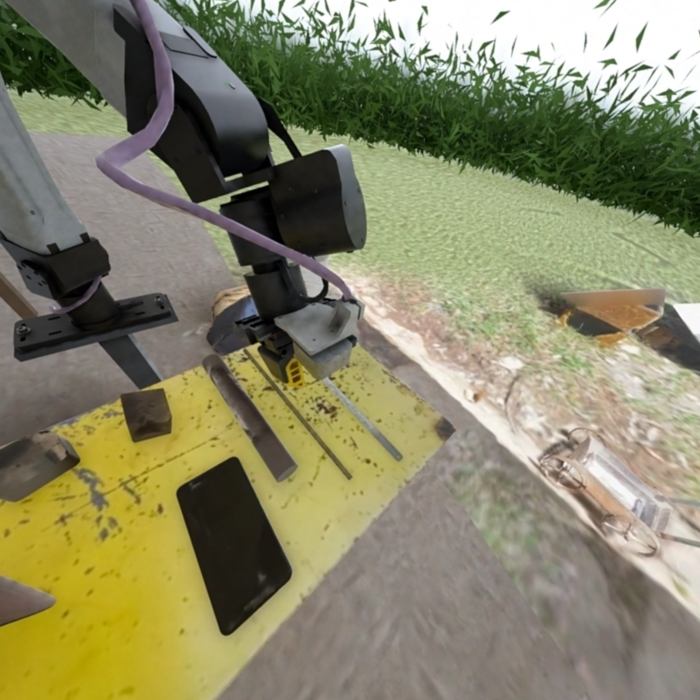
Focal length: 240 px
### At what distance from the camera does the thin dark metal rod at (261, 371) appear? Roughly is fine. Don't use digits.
forty-one centimetres

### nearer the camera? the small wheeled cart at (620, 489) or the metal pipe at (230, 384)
the metal pipe

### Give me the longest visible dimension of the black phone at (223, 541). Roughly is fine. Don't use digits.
fifteen centimetres

